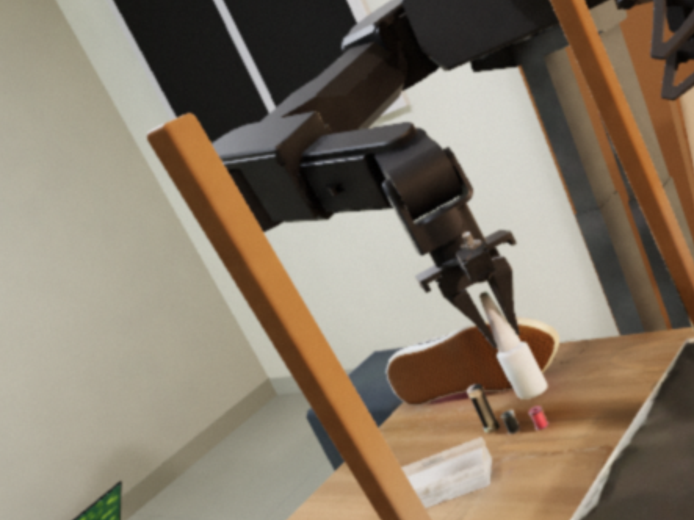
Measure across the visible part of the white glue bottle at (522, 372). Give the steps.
Actual size ≈ 5.5 cm
Endpoints: (511, 349), (534, 396)
Size in pixels = sqrt((534 - 511)^2 + (396 - 349)^2) = 52 px
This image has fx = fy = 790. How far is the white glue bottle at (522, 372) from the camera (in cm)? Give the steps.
Distance = focal length * actual size / size in pixels = 790 * 5.5 / 52 = 83.6 cm
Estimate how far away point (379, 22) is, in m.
1.113
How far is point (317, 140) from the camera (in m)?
0.897
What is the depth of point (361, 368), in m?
2.492
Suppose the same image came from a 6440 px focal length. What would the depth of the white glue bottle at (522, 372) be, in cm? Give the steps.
Distance = focal length * actual size / size in pixels = 6440 * 5.5 / 52 = 681.2 cm
